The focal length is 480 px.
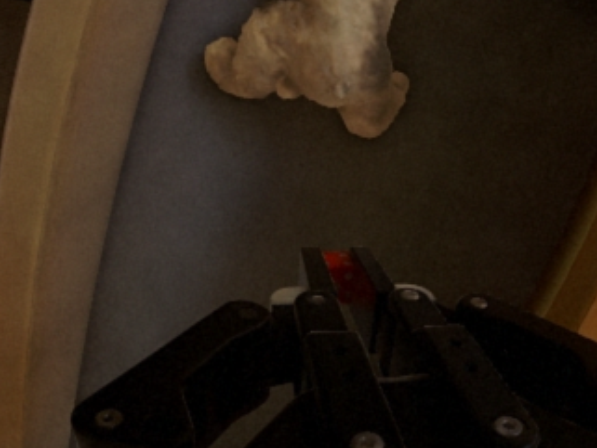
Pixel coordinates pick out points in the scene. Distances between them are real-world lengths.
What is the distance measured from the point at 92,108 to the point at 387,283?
17.0 centimetres

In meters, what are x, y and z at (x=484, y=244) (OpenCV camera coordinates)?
(0.172, 0.018, 0.424)

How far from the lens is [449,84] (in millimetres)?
371

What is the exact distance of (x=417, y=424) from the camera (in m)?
0.084

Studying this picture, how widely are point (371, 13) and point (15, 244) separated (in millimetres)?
233

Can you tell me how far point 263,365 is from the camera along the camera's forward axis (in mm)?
118

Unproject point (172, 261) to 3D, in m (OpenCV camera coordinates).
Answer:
(-0.106, 0.031, 0.395)

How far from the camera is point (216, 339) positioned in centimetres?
10.5

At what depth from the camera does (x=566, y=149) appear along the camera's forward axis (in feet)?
1.319

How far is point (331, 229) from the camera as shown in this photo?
40.2 cm

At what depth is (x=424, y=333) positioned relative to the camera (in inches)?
4.05

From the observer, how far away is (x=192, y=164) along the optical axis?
36.9 cm

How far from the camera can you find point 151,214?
379 millimetres

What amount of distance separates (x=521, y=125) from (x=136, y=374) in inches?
15.52

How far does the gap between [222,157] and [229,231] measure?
0.062m

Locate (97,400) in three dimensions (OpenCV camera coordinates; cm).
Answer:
(-3.7, 3.3, 8.1)

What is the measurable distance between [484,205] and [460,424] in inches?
14.22

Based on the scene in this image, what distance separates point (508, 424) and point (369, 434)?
0.026m
